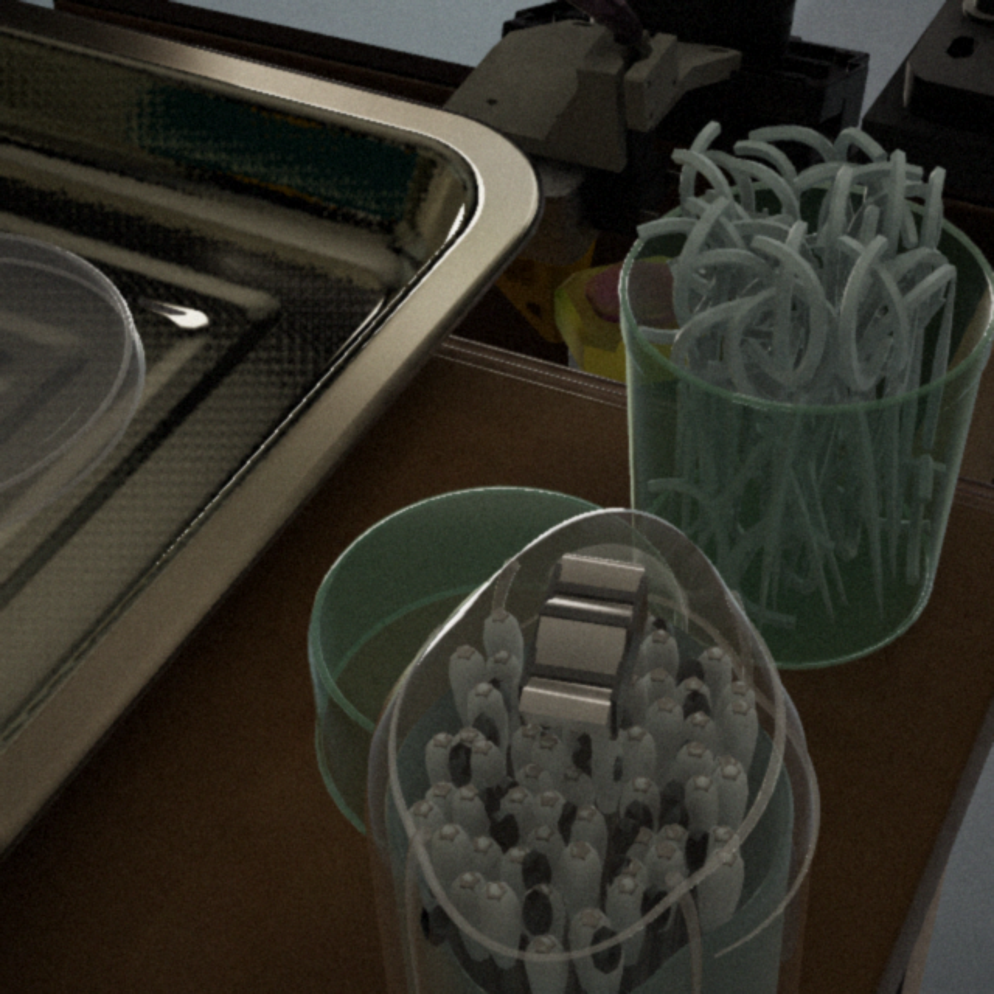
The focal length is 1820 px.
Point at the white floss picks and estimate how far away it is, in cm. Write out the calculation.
Pixel: (768, 362)
Endpoints: (672, 259), (956, 271)
Size in pixels = √((956 − 672)² + (271 − 259)²) = 284 px
Physical size ≈ 4.2 cm
Depth = focal length × physical size / size in pixels = 1820 × 4.2 / 284 = 26.9 cm
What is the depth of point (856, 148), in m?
0.526
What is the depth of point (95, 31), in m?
0.431
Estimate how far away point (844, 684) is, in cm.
31.1
